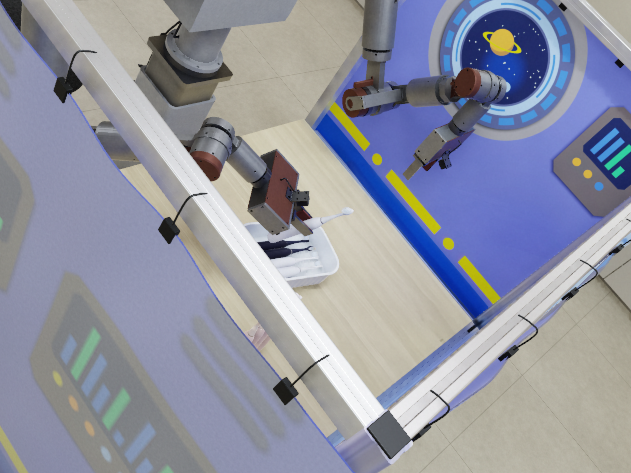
| camera range to the black electric toothbrush located at (x=288, y=252) | 166 cm |
| nearest pick (pixel (x=98, y=300), the white electric toothbrush located at (x=310, y=222)) | pixel (x=98, y=300) |
| depth of pixel (x=532, y=412) | 291 cm |
| straight-line distance the white electric toothbrush located at (x=310, y=222) to pixel (x=532, y=412) | 187 cm |
| closest to lens, pixel (x=486, y=91) or pixel (x=12, y=33) | pixel (x=12, y=33) |
| depth to pixel (x=189, y=82) | 155 cm |
| camera-to-pixel (x=80, y=281) distance | 76 cm |
| direct distance the black electric toothbrush located at (x=288, y=252)–pixel (x=12, y=33) | 102 cm |
